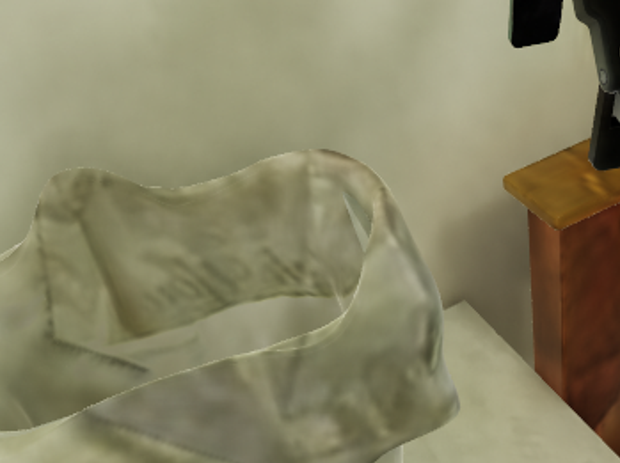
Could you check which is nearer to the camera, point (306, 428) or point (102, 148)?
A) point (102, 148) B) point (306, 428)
B) point (306, 428)
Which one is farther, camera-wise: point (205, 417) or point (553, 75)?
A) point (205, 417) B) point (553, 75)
B) point (553, 75)
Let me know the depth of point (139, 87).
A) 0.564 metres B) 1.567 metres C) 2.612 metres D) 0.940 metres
A) 0.564 metres
